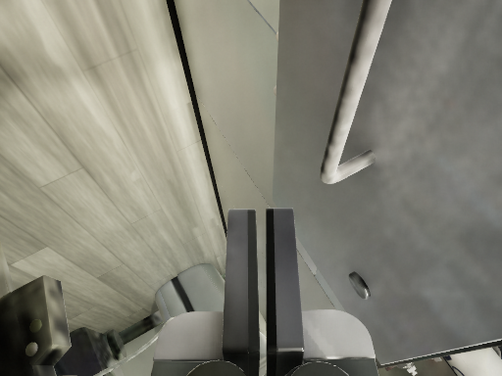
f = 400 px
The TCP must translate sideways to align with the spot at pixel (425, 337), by 91 mm right.
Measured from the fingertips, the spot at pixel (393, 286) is 146 mm away.
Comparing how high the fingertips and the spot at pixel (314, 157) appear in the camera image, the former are lower.
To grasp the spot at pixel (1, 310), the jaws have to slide left.
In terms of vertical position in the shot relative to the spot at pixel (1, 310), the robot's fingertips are further up.
